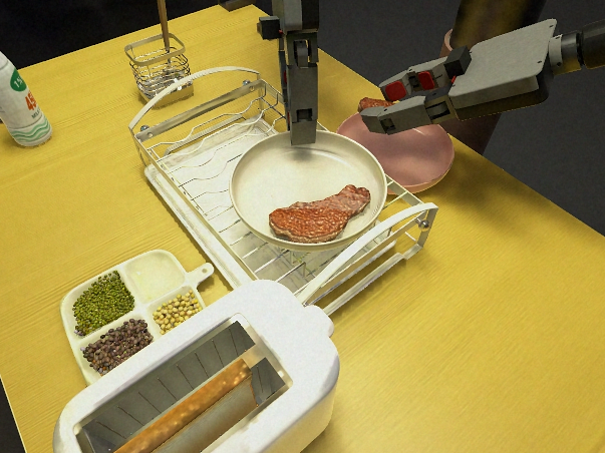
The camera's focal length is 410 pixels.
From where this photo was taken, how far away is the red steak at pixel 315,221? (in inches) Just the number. 21.3
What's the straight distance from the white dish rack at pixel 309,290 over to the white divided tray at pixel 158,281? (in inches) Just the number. 9.9
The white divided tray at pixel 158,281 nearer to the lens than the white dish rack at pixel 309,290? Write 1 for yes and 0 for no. 0
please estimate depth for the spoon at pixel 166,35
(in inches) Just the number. 32.1
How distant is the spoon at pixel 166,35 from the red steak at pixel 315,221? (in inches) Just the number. 21.4
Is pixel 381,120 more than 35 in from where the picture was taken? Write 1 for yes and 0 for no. 0
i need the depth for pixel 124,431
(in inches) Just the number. 15.2
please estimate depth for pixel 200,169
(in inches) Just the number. 28.5
